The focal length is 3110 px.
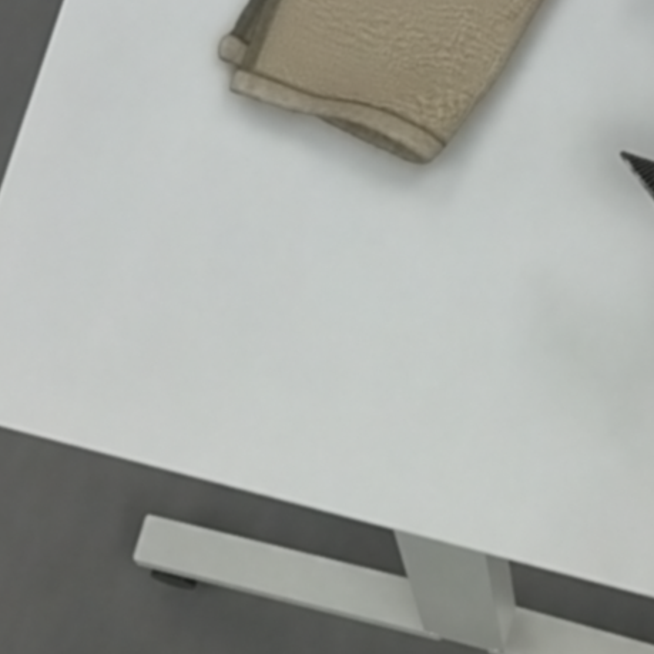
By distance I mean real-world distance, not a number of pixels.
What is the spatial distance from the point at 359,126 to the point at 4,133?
0.95 meters

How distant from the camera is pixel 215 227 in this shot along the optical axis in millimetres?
2005

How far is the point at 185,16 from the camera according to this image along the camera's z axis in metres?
2.05

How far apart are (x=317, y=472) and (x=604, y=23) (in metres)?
0.35

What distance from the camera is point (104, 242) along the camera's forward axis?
6.592 ft

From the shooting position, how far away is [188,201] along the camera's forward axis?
2.01 metres

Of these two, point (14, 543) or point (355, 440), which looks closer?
point (355, 440)

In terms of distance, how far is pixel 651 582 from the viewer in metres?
1.91

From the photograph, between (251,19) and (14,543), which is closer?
(251,19)

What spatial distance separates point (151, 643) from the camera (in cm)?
274.6

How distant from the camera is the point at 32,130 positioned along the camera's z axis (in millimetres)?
2037

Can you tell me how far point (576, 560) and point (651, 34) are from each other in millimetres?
353

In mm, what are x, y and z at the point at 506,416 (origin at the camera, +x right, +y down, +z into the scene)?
(113, 56, 1950)

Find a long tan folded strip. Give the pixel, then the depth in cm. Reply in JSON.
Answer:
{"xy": [382, 17], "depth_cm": 203.0}

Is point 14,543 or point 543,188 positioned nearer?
point 543,188

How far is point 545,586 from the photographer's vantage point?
8.932 feet

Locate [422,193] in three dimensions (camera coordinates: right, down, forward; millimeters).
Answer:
(61, -86, 2000)

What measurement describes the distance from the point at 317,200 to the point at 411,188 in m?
0.06
